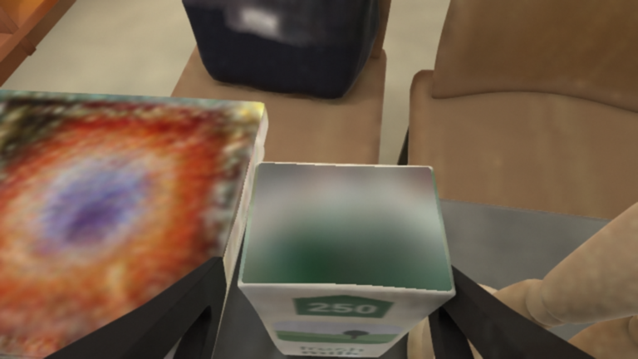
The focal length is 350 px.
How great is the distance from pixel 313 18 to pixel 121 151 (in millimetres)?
446

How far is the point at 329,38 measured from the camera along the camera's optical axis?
58.6 cm

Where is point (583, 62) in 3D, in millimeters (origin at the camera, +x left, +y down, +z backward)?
(-487, -215, -651)

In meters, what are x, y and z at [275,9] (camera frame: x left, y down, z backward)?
(0.071, -0.276, -0.575)

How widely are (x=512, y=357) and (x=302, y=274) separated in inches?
1.80

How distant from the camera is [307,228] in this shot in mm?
93

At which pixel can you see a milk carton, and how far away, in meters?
(368,287), 0.085 meters

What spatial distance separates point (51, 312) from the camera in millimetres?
161

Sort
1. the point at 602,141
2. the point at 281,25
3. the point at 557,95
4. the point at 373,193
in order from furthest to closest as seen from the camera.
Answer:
1. the point at 557,95
2. the point at 602,141
3. the point at 281,25
4. the point at 373,193

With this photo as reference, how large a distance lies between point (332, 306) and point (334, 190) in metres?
0.033

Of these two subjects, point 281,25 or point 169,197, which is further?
point 281,25

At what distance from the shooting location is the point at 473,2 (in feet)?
1.849

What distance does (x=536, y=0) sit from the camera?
0.583 meters

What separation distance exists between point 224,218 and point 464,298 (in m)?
0.134

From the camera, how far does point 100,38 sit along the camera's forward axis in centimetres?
152.0

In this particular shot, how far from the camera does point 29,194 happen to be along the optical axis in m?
0.192

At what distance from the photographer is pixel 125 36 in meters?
1.526

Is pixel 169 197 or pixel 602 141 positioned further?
pixel 602 141
